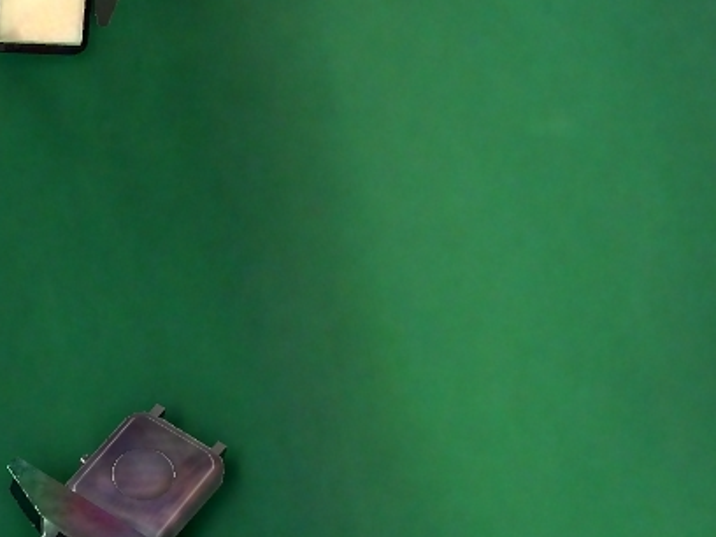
1. Between point <11, 37> and point <167, 476>, what's the distance (m)? Digits only.
0.19
2. For the log: distance between point <16, 34> and point <127, 476> (m)? Digits only.
0.19
3. Less than 2.7 m between the lens and point <11, 37>?
yep
4. how far is point <165, 509> from point <114, 439> in real life
(Unit: m) Digits only.
0.03
5. Along the viewing direction, how far away is point <165, 509> (m)? Digits only.
1.37
6. How far from the camera would you say point <11, 11> is (m)? Digits only.
1.50
